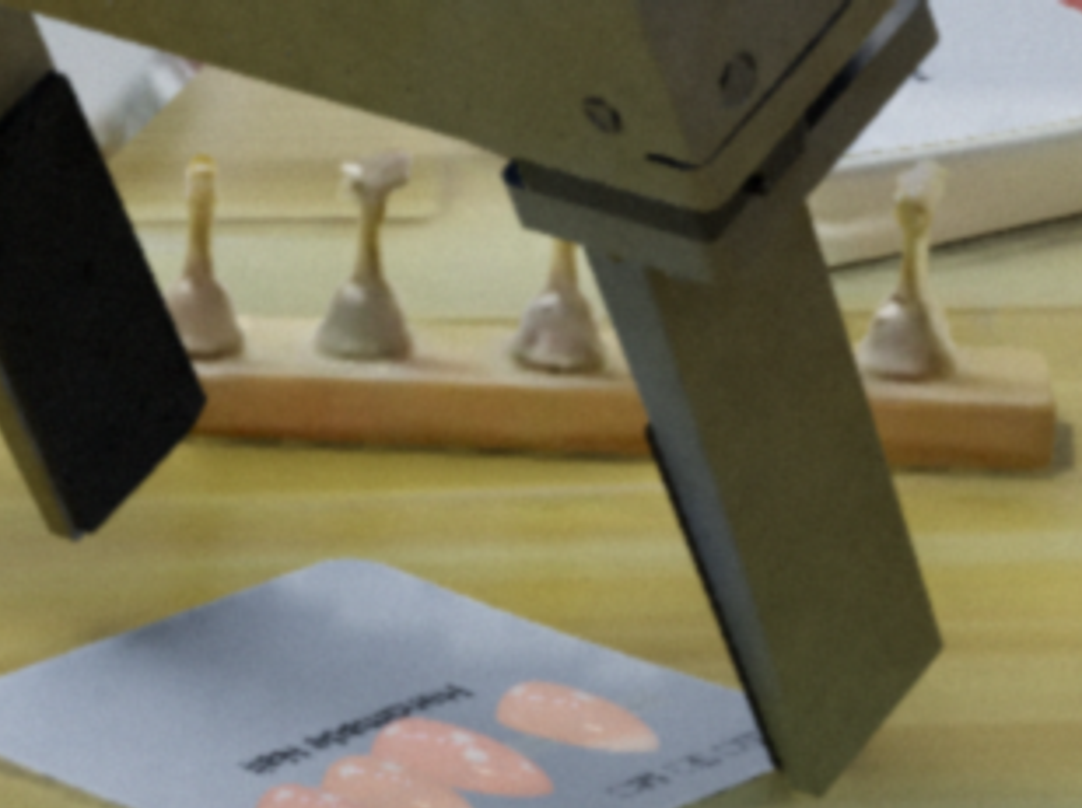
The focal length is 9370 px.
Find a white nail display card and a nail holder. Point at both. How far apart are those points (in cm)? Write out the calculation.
White nail display card: at (467, 771), depth ≈ 99.4 cm
Nail holder: at (358, 309), depth ≈ 109.8 cm
Gap across the image ≈ 5.6 cm
Depth gap = 109.8 − 99.4 = 10.4 cm
Total distance = √(gap across the image² + depth gap²) = √(5.6² + 10.4²) = 11.8 cm
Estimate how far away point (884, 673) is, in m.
0.975
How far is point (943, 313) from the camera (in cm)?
110.3
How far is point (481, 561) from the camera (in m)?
1.064
